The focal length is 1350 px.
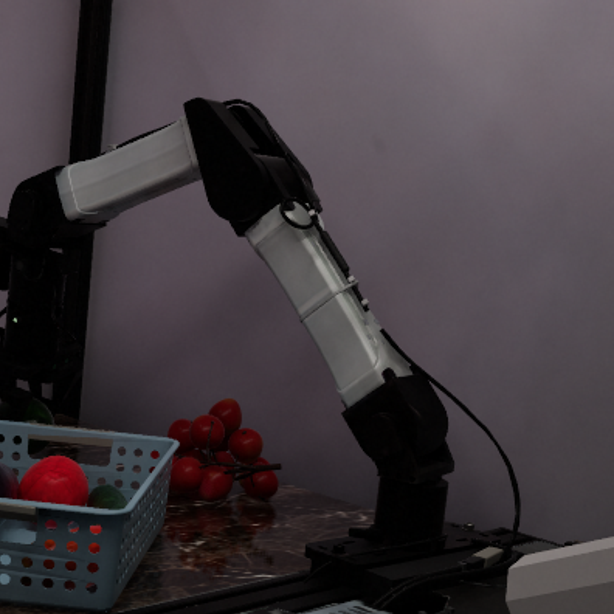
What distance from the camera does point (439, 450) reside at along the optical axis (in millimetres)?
1234

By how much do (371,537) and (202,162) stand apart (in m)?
0.38

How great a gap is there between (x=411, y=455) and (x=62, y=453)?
538 mm

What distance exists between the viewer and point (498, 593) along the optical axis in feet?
3.80

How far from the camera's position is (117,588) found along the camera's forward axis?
1.02m

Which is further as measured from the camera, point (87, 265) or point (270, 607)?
point (87, 265)

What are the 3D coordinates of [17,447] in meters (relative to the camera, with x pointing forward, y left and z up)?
(1.278, 0.273, -0.133)

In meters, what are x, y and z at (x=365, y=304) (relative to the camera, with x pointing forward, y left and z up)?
(1.217, -0.053, 0.002)

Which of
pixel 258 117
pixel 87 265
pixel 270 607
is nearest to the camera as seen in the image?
pixel 270 607

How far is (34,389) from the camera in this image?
150.7 centimetres

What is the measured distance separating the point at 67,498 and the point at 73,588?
0.572 feet

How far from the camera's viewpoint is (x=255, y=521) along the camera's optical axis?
4.372 ft

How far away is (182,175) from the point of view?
1.31m

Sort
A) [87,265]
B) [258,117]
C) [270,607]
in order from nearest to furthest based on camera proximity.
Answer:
[270,607]
[258,117]
[87,265]

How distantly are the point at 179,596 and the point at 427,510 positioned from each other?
0.24 m

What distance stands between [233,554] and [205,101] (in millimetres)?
416

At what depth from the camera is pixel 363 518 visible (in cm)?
138.7

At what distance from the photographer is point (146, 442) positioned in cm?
127.2

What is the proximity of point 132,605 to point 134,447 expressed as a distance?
25.1 cm

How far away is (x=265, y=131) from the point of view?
4.290ft

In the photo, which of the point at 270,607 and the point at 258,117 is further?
the point at 258,117

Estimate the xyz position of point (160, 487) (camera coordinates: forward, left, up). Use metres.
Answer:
(1.197, 0.131, -0.161)
